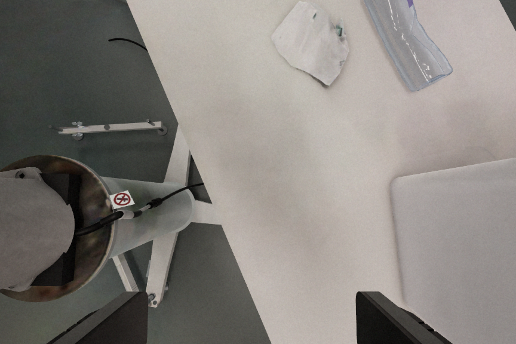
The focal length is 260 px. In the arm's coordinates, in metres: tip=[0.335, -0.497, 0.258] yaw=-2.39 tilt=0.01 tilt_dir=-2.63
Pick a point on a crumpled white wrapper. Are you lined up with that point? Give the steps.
Crumpled white wrapper: at (315, 33)
Spot straight below the gripper: (255, 220)
Gap right in the picture: about 0.092 m
Gap up in the picture: about 0.295 m
Picture right, in the arm's axes = (cos(yaw), sin(yaw)) = (cos(-2.39), sin(-2.39)) = (-0.731, -0.683)
Picture up, in the arm's axes = (-sin(yaw), cos(yaw)) = (0.683, -0.731)
Move = gap right * picture right + gap up * picture up = 0.092 * (-0.731, -0.683) + 0.295 * (0.683, -0.731) = (0.134, -0.278) m
Target = tip + move = (0.335, -0.497) + (0.134, -0.278) = (0.469, -0.775) m
Length of the move = sqrt(0.134^2 + (-0.278)^2) = 0.309 m
Lined up (within 0.02 m)? 0.309 >= 0.02, so no
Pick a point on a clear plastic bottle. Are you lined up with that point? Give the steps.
Clear plastic bottle: at (411, 54)
Spot straight below the gripper: (255, 220)
Gap right in the picture: about 0.235 m
Gap up in the picture: about 0.255 m
Picture right, in the arm's axes = (cos(yaw), sin(yaw)) = (cos(-2.39), sin(-2.39)) = (-0.731, -0.683)
Picture up, in the arm's axes = (-sin(yaw), cos(yaw)) = (0.683, -0.731)
Move = gap right * picture right + gap up * picture up = 0.235 * (-0.731, -0.683) + 0.255 * (0.683, -0.731) = (0.002, -0.347) m
Target = tip + move = (0.335, -0.497) + (0.002, -0.347) = (0.337, -0.844) m
Length of the move = sqrt(0.002^2 + (-0.347)^2) = 0.347 m
Lined up (within 0.02 m)? 0.347 >= 0.02, so no
